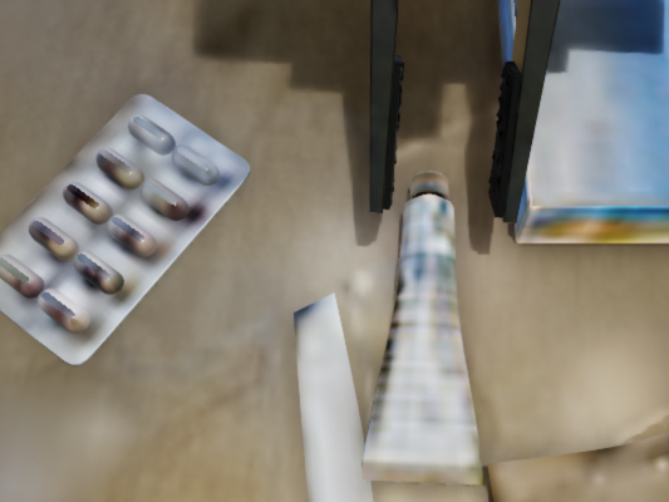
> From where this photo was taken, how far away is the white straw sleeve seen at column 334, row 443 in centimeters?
26.4 cm
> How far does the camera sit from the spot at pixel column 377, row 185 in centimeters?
25.4 cm
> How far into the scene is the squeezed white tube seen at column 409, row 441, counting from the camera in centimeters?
26.1 cm
